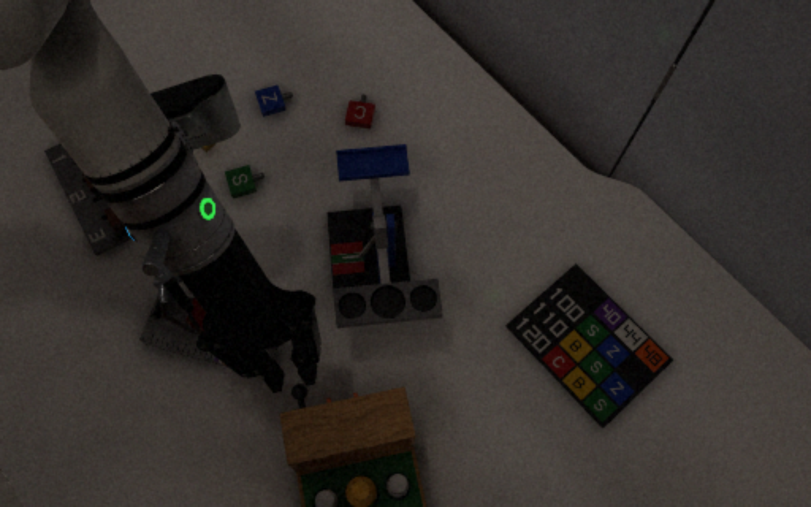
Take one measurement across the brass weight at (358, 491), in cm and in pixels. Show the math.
Actual size ≈ 2.4 cm
Endpoints: (345, 491), (376, 491)
Apparent size = 376 − 345 = 31 px
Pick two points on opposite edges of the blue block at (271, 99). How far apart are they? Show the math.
Actual size ≈ 3.6 cm
Endpoints: (258, 104), (292, 94)
Apparent size = √((292 − 258)² + (104 − 94)²) = 35 px
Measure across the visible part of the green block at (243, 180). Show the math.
Actual size ≈ 3.5 cm
Endpoints: (228, 185), (264, 175)
Apparent size = √((264 − 228)² + (185 − 175)²) = 37 px
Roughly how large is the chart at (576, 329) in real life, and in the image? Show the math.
Actual size ≈ 12.0 cm
Endpoints: (541, 293), (638, 394)
Apparent size = √((638 − 541)² + (394 − 293)²) = 140 px
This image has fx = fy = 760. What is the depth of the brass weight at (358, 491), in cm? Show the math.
Depth = focal length × actual size / apparent size = 760 × 2.4 / 31 = 58.8 cm
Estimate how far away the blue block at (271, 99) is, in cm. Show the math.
Depth = focal length × actual size / apparent size = 760 × 3.6 / 35 = 78.2 cm
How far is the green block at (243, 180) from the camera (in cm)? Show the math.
Depth = focal length × actual size / apparent size = 760 × 3.5 / 37 = 71.9 cm
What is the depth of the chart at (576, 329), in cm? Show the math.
Depth = focal length × actual size / apparent size = 760 × 12.0 / 140 = 65.1 cm
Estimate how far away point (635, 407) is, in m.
0.659
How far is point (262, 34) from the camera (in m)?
0.795
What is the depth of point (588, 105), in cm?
72.6
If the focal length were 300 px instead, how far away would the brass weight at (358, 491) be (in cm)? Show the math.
Depth = focal length × actual size / apparent size = 300 × 2.4 / 31 = 23.2 cm
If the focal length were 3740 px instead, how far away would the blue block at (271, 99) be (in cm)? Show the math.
Depth = focal length × actual size / apparent size = 3740 × 3.6 / 35 = 384.7 cm
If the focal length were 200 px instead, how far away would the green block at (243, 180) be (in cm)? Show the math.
Depth = focal length × actual size / apparent size = 200 × 3.5 / 37 = 18.9 cm
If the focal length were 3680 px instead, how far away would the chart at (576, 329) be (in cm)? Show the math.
Depth = focal length × actual size / apparent size = 3680 × 12.0 / 140 = 315.4 cm
